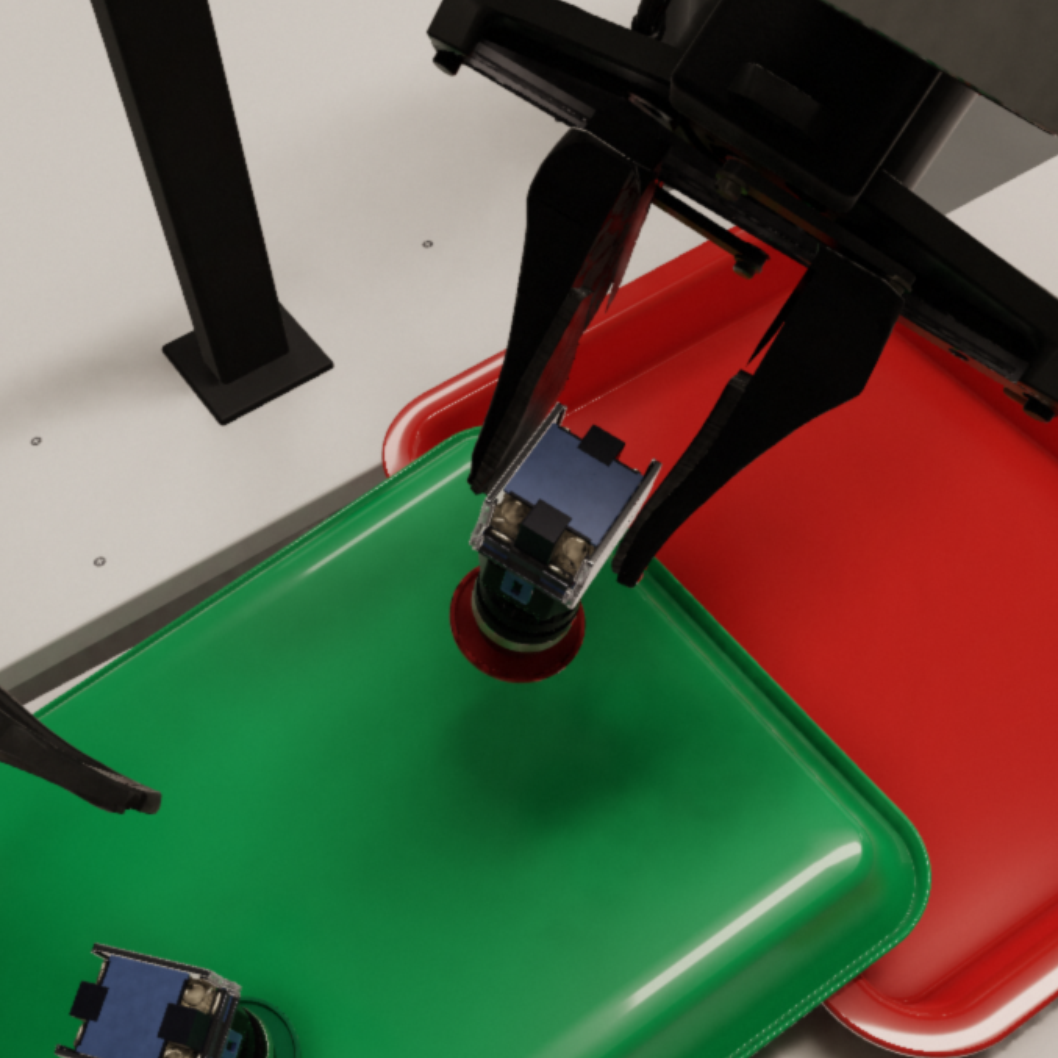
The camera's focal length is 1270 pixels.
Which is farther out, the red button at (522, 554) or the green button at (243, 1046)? The green button.
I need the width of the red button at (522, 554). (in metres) Approx. 0.029 meters.
